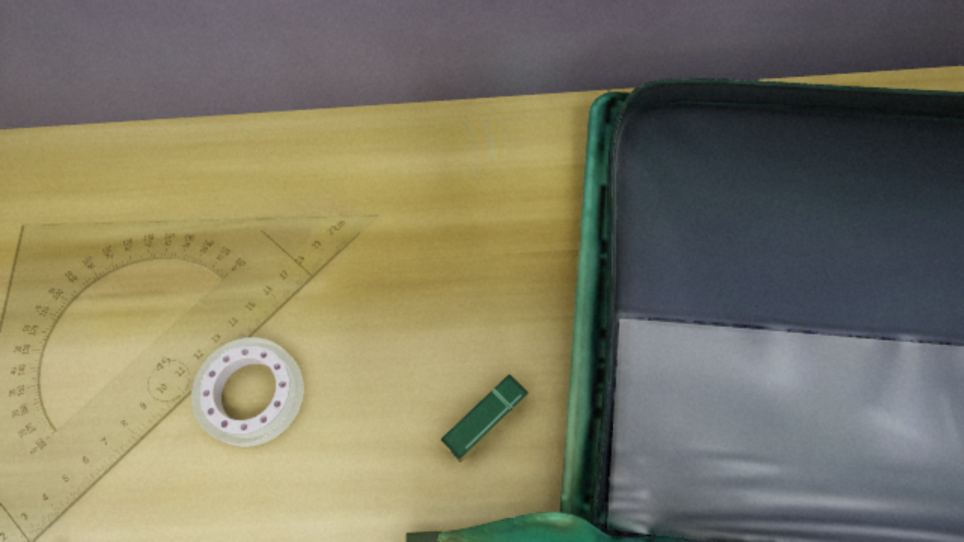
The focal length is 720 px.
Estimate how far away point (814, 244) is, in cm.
28.3
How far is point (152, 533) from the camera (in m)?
0.287
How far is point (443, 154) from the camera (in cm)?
35.1
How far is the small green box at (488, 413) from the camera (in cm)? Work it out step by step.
Actual size: about 3.9 cm
Edge pixels: (450, 452), (519, 383)
Size in pixels = sqrt((519 - 450)^2 + (452 - 383)^2) = 98 px
Depth = focal length * actual size / size in pixels = 720 * 3.9 / 98 = 28.7 cm
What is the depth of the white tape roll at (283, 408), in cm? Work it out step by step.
Actual size: about 4.4 cm
Edge pixels: (207, 432), (287, 352)
Size in pixels = sqrt((287 - 207)^2 + (432 - 352)^2) = 113 px
Depth = focal length * actual size / size in pixels = 720 * 4.4 / 113 = 28.0 cm
